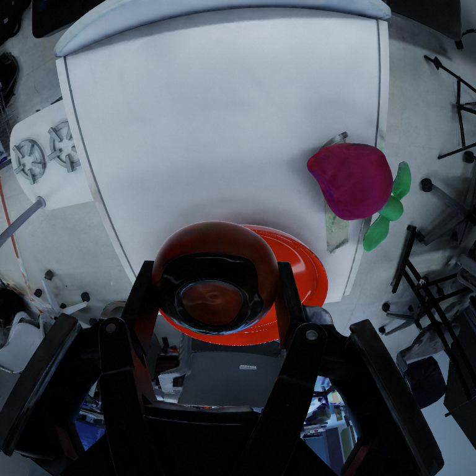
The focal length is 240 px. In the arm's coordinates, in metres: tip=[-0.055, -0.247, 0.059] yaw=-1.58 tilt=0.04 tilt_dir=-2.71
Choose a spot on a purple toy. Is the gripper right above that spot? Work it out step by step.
Purple toy: at (349, 195)
Going straight down, the gripper lands at: (222, 196)
Error right in the image ≈ 0.087 m
Error up in the image ≈ 0.022 m
Image right, in the arm's axes = (cos(yaw), sin(yaw)) = (cos(-1.58), sin(-1.58)) = (-0.009, -1.000)
Image up, in the arm's axes = (-sin(yaw), cos(yaw)) = (1.000, -0.009)
Move = error right * image right + error up * image up = 0.087 * (-0.009, -1.000) + 0.022 * (1.000, -0.009) = (0.021, -0.087) m
Goal = tip + move = (-0.055, -0.247) + (0.021, -0.087) = (-0.034, -0.334) m
Distance to move = sqrt(0.021^2 + (-0.087)^2) = 0.089 m
Lined up (within 0.02 m)? 0.089 >= 0.02, so no
